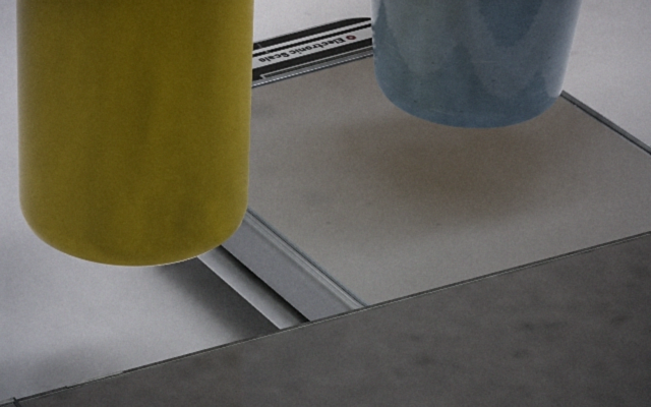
1. From the camera, how far is the spot at pixel (611,300)?
Depth: 58.8cm.
2. What's the camera depth reading for the spot at pixel (229,288)?
The spot at pixel (229,288) sits about 76.4cm away.
3. Say the depth of the spot at pixel (438,7).
Depth: 70.8cm.
